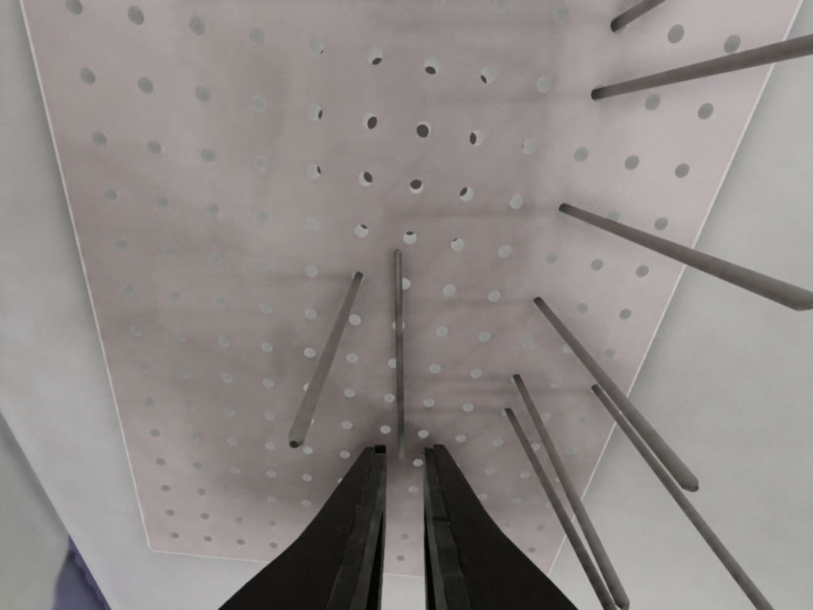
To bring the jaws onto the surface at (786, 129) vertically in the wrist view, the gripper should travel 3 inches up.
The lateral move that lines the hand up with the surface at (692, 271) is 3 inches to the right.
Measured against the claw, the surface at (704, 606) lies right.
Going by the hand-eye camera, the hand must shift toward the surface at (704, 606) down.
The lateral correction needed for the surface at (786, 129) is to the right.
